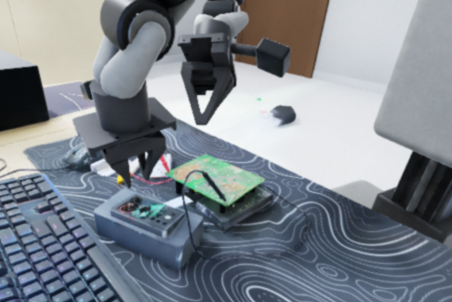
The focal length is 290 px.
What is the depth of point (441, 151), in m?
0.462
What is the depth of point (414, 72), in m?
0.476
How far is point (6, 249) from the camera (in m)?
0.358
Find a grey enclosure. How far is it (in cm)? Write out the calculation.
Location: (152, 241)
Endpoints: (134, 250), (157, 199)
Size in the image = √((157 − 134)² + (250 − 199)²) = 56 px
True size ≈ 8.0 cm
Depth = focal length × true size / size in the image = 290 × 8.0 / 56 = 41.4 cm
